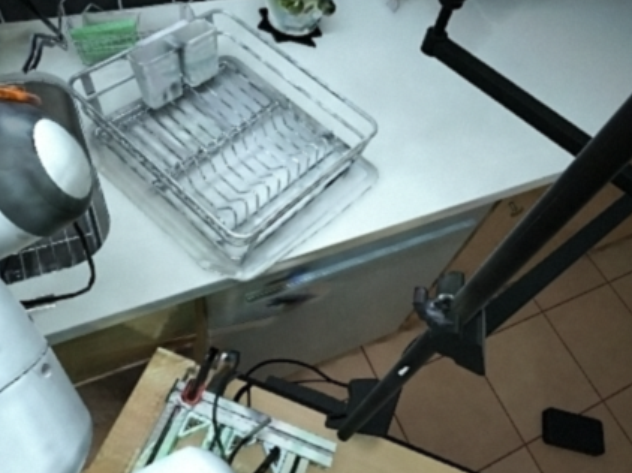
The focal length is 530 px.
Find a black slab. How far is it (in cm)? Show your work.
Pixel: (571, 430)
Edge pixels: (542, 424), (603, 439)
Span in the image = √((603 − 542)² + (439 − 424)²) = 63 px
Actual span ≈ 19.1 cm
Distance from the camera = focal length × actual span / span in the image = 530 × 19.1 / 63 = 160.7 cm
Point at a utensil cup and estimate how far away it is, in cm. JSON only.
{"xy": [156, 63], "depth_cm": 83.6}
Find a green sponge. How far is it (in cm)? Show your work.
Pixel: (96, 30)
Edge pixels: (72, 36), (135, 25)
Span in the image = √((135 − 72)² + (36 − 25)²) = 64 px
Actual span ≈ 10.8 cm
Distance from the camera = focal length × actual span / span in the image = 530 × 10.8 / 64 = 89.4 cm
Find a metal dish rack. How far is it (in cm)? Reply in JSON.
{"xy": [92, 93], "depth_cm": 82.5}
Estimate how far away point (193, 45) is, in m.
0.879
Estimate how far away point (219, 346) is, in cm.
107.5
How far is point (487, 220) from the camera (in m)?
1.170
